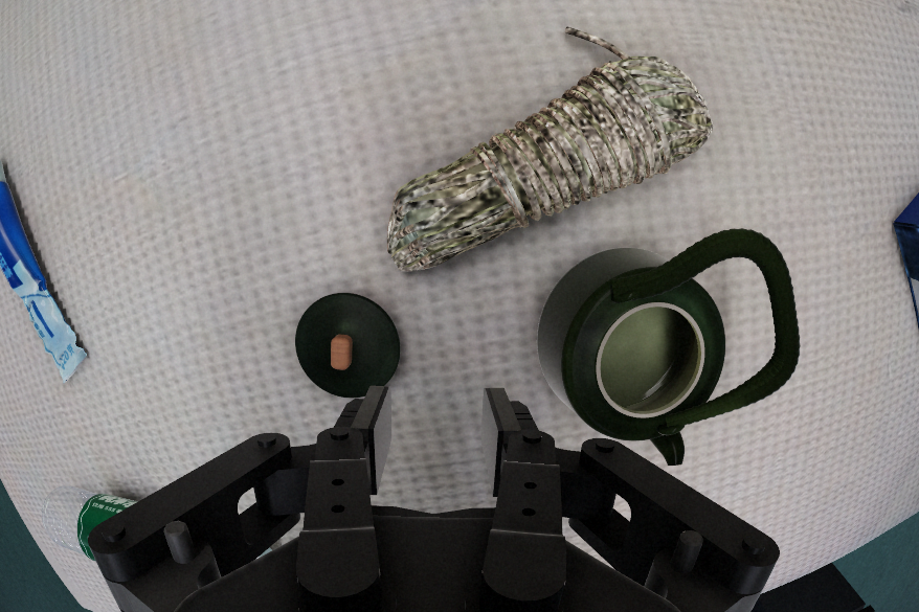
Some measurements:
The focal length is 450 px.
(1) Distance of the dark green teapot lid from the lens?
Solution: 9.4 in
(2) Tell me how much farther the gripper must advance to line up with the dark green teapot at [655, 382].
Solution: 3.6 in
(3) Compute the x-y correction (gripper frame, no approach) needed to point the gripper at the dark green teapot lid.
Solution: Left by 1.6 in, then up by 0.1 in
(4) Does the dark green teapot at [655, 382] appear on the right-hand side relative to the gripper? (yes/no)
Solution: Yes
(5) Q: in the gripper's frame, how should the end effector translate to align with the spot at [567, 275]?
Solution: Right by 2.6 in, then up by 1.6 in
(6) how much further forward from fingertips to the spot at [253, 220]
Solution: 4.4 in
